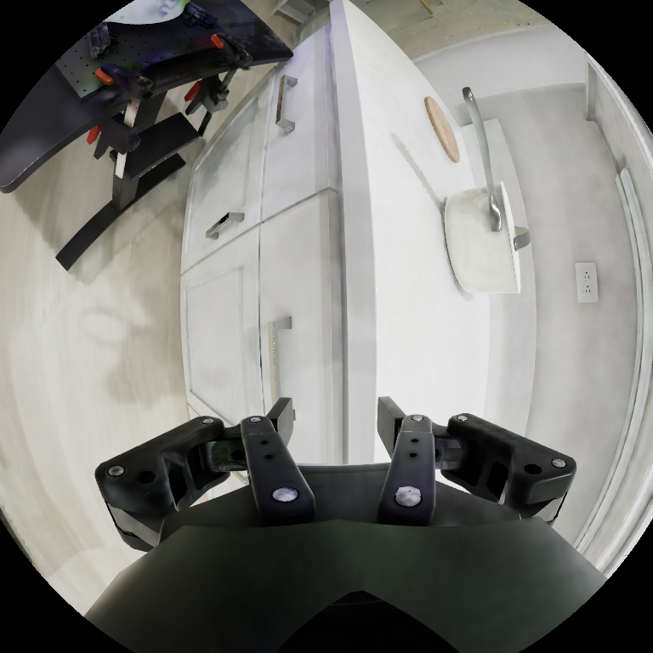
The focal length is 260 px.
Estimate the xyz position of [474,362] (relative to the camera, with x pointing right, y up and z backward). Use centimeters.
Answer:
(34.2, -8.4, -53.5)

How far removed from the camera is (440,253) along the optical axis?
1.197 feet

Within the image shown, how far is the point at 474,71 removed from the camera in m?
0.558

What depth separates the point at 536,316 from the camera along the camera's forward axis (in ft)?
1.937

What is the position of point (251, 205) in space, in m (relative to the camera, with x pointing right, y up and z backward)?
(-0.140, 0.225, -0.436)

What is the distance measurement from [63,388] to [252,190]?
3.148 feet

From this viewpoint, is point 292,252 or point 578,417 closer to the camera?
point 292,252

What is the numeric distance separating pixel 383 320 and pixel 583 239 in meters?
0.755

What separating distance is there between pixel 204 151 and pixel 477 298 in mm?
970

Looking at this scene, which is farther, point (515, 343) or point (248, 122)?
point (515, 343)

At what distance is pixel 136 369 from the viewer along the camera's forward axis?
806 millimetres

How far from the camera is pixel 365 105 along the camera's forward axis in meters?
0.235

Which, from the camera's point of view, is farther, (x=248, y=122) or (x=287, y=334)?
(x=248, y=122)

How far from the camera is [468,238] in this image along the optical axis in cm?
34.3

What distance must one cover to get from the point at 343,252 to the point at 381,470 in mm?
279

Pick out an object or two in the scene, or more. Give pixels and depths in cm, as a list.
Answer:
- brown round trivet (446, 139): 44.7 cm
- drawer (290, 140): 35.3 cm
- cream pot (477, 269): 35.6 cm
- door (217, 213): 58.5 cm
- cream lid (516, 238): 31.2 cm

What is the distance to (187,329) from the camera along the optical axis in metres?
0.788

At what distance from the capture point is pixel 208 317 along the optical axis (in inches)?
24.53
